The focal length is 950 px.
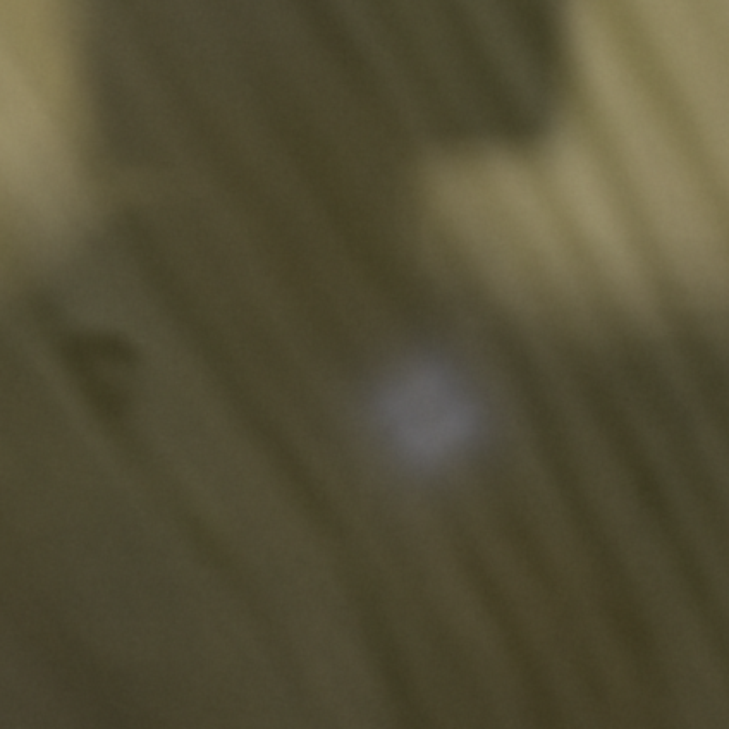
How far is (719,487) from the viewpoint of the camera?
10.1cm

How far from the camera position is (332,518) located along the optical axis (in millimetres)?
102

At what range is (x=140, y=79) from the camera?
0.09 metres

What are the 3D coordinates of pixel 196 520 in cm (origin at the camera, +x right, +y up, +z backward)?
(-1.8, -1.7, -10.2)

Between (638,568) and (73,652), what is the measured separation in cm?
6.4

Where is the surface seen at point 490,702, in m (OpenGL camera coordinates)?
(0.014, -0.039, -0.106)

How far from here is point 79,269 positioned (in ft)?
0.32

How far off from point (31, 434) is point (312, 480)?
0.03 m

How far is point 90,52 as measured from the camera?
3.67 inches

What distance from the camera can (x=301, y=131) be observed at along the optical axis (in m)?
0.09

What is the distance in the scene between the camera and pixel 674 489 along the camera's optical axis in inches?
3.97

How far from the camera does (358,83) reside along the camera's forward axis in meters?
0.09

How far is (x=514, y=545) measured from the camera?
0.10 meters

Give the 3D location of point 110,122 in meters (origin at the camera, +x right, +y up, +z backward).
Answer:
(-0.024, 0.023, -0.094)
